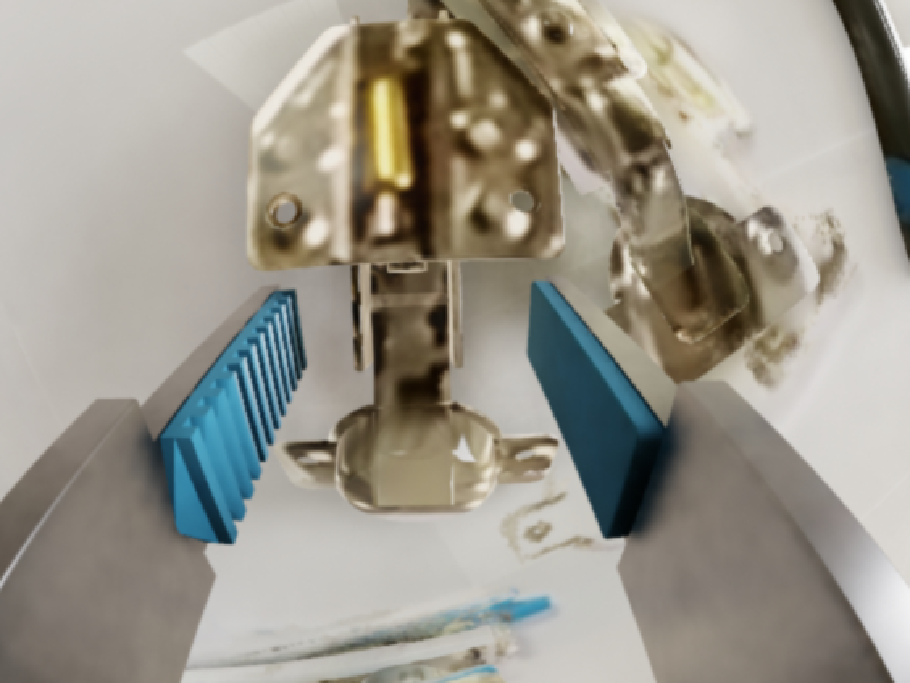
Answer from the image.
Q1. Operator question: is the spot at 689,112 to the gripper's left in this view? Return JSON.
A1. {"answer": false}

Q2. Quick one: lateral offset from the jaws to the spot at 39,79, in centimeters? Return JSON. Use signs: + is right.
A2. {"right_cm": -11.5}

Q3. how far is the spot at 689,112 in front of gripper along the direction its pointing
[centimeters] Return JSON.
A3. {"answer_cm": 2.9}

Q4. Advance the TCP 5 centimetres along its approach direction: would it remain short of the spot at 39,79? Return JSON.
A4. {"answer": false}

Q5. How far up or down in the gripper frame must the TCP shift to be aligned with the spot at 689,112, in centimeters? Return JSON. Use signs: + is down.
A5. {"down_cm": -4.8}

